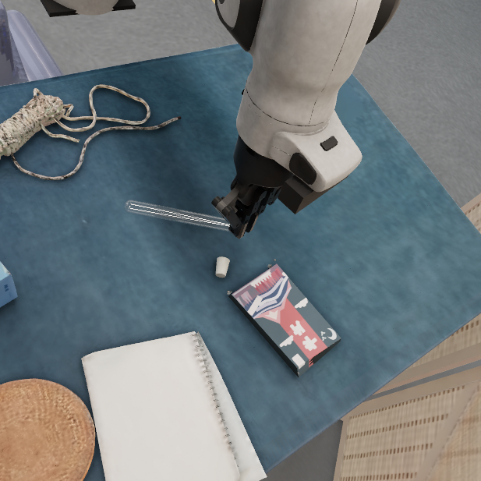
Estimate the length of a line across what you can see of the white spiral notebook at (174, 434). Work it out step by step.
Real span ≈ 17.6 cm
Edge pixels: (99, 449), (241, 421)
Apparent span = √((241 − 99)² + (449 − 421)²) = 145 px
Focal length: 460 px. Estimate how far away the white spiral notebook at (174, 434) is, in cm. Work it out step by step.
Depth = focal length × real span ÷ apparent span = 460 × 17.6 ÷ 145 = 55.8 cm
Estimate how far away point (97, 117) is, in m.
0.750
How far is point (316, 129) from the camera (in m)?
0.429
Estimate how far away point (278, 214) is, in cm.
78.0
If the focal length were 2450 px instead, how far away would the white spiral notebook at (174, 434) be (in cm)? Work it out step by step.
Depth = focal length × real span ÷ apparent span = 2450 × 17.6 ÷ 145 = 297.4 cm
